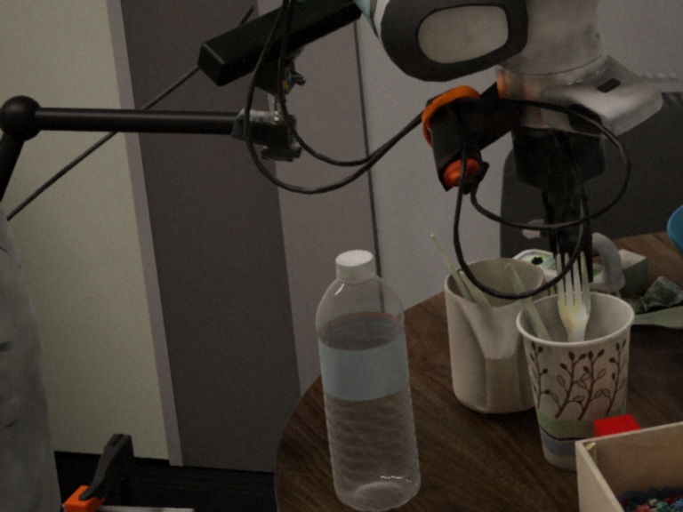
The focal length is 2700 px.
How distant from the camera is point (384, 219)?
13.005ft

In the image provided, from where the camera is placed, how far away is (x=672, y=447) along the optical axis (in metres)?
1.963

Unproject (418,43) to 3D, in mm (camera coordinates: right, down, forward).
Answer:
(58, -162, 2052)

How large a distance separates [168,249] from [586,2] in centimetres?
208.6

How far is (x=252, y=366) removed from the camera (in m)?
4.147

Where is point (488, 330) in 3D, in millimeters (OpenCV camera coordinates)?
(113, 57, 2071)

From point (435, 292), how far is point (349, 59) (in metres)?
0.380

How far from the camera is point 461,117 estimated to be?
7.024 ft

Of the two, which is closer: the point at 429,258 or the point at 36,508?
the point at 36,508

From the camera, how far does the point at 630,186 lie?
340.7cm

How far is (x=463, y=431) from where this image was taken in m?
2.109

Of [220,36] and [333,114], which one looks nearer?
[220,36]

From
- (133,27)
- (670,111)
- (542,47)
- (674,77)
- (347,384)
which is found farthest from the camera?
(133,27)

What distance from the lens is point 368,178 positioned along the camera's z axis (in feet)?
12.902

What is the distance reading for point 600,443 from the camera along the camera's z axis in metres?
1.950

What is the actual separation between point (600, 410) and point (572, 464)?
5.2cm

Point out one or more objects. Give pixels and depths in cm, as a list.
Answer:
- fork (575, 332): 203.6 cm
- clear plastic water bottle (373, 444): 197.7 cm
- crumpled wrapper (663, 294): 228.0 cm

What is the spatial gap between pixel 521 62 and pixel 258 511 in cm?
211.1
